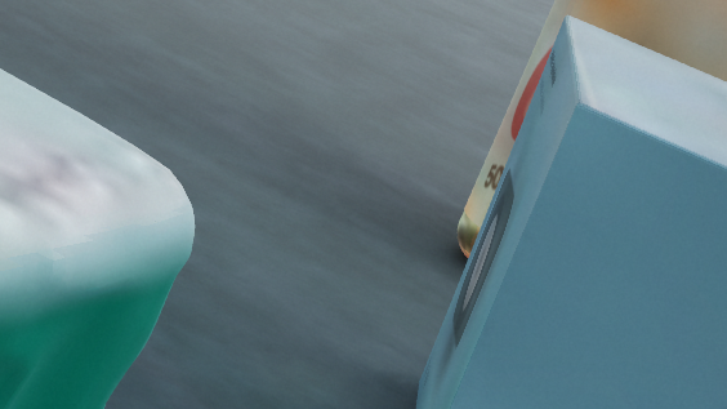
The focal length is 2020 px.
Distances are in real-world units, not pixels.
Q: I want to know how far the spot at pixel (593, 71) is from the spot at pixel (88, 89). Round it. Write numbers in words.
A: Twenty centimetres.
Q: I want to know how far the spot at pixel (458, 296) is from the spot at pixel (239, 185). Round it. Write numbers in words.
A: Eleven centimetres.
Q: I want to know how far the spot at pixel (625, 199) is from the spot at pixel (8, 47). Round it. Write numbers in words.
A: Twenty-four centimetres.
